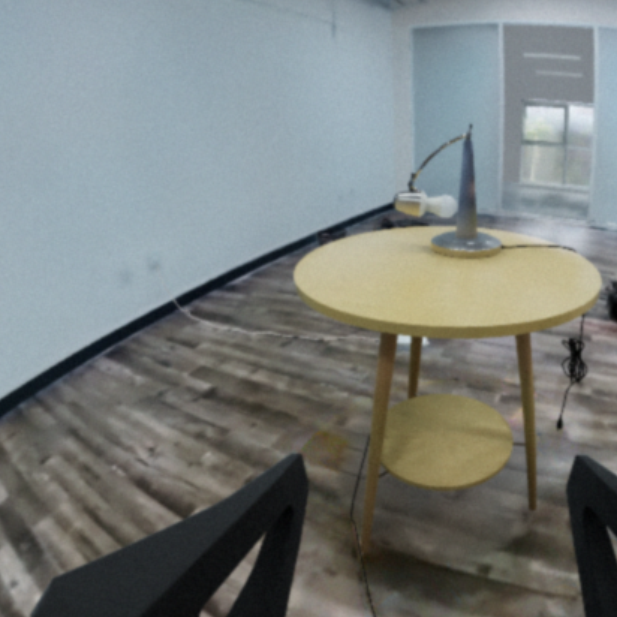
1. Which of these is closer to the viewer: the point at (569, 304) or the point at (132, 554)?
the point at (132, 554)
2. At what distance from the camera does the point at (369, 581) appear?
approximately 864 mm
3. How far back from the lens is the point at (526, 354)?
approximately 775 mm
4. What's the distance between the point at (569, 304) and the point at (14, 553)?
approximately 1701 mm
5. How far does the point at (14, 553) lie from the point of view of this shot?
approximately 997 mm
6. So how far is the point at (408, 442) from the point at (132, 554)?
approximately 982 mm
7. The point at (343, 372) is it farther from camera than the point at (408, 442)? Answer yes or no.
yes
